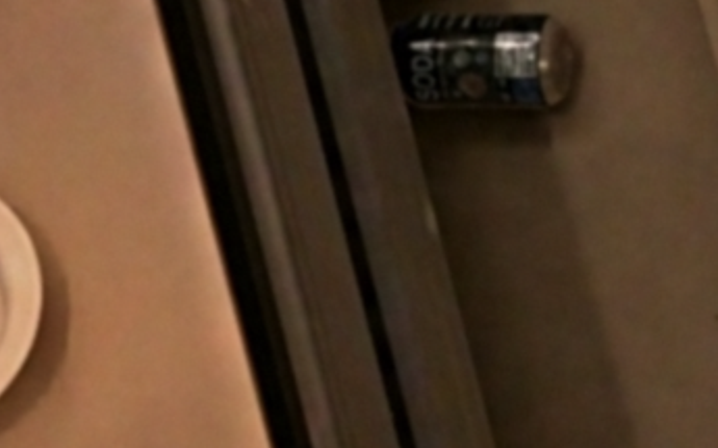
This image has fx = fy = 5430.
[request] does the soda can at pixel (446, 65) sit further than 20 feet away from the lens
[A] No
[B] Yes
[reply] A
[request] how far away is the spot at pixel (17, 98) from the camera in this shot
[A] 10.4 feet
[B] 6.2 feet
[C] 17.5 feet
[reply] A
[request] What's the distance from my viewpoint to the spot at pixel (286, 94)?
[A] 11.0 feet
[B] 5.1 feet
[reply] A
